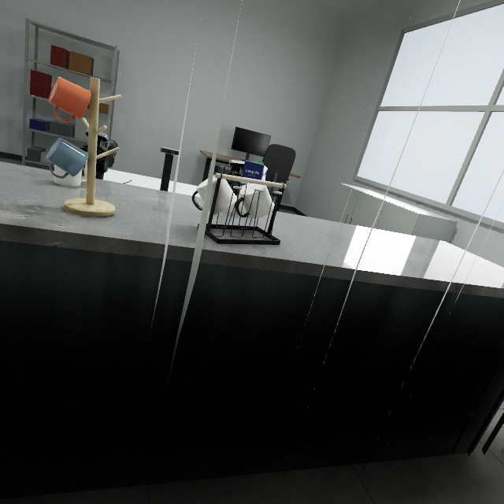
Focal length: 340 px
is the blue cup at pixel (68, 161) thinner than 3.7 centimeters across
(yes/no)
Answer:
no
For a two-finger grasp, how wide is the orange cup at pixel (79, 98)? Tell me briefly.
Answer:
About 9.2 centimeters.
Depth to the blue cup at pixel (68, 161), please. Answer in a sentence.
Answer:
I'd say 83.2 centimeters.
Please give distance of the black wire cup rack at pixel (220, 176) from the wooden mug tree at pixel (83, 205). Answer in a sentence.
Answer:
It comes to 37.5 centimeters.
